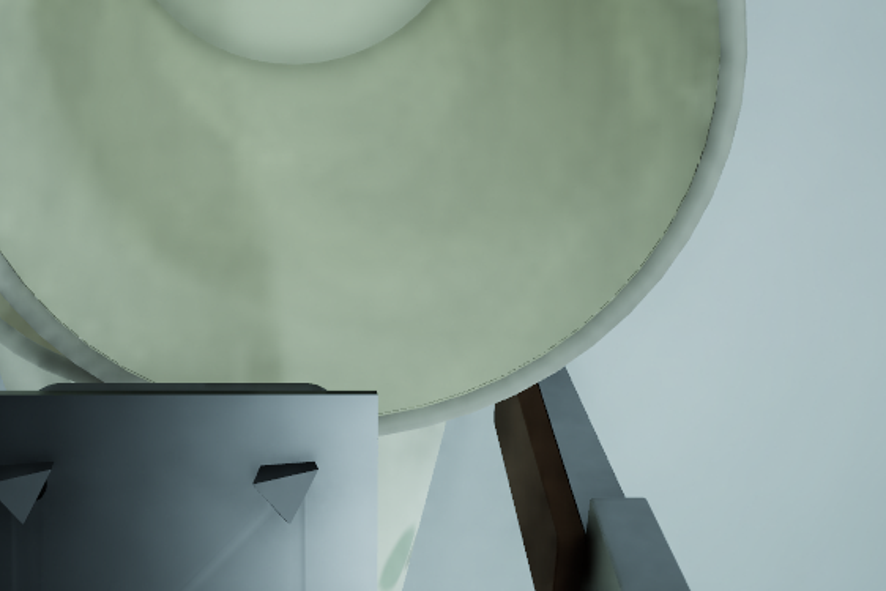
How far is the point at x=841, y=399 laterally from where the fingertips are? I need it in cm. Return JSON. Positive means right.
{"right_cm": 11}

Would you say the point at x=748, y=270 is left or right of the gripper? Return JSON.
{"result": "right"}

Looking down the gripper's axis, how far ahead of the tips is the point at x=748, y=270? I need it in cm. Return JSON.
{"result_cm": 4}

